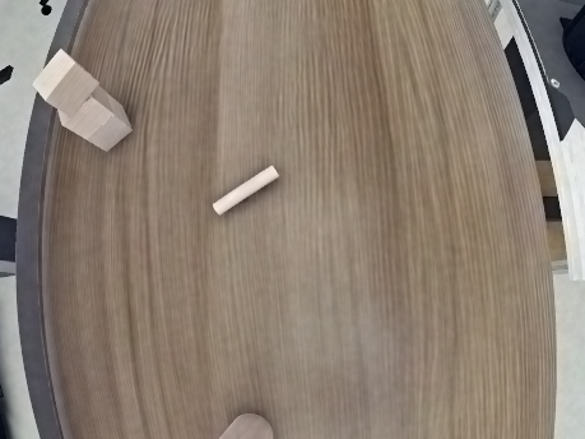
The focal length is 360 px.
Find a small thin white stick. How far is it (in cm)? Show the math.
Location: (267, 174)
Edges: (215, 209), (275, 171)
Size in the image = sqrt((275 - 215)^2 + (209 - 171)^2) = 71 px
Physical size ≈ 4.6 cm
Depth = focal length * physical size / size in the image = 360 * 4.6 / 71 = 23.3 cm
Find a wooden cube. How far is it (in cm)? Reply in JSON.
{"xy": [111, 132], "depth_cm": 22.1}
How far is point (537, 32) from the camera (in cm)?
23.4
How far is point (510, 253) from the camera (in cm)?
22.6
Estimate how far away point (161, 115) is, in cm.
23.7
